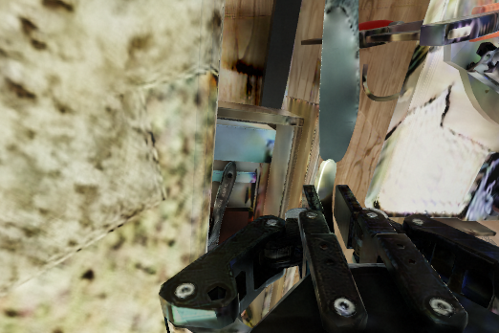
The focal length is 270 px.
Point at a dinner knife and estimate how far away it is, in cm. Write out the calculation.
Pixel: (336, 40)
Opposite edges: (319, 115), (357, 117)
Apparent size = sqrt((357 - 319)^2 + (117 - 115)^2) = 38 px
True size: about 2.0 cm
Distance = focal length * true size / apparent size = 270 * 2.0 / 38 = 14.2 cm
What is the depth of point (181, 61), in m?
0.115
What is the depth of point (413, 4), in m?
1.061
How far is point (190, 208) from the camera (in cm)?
14.2
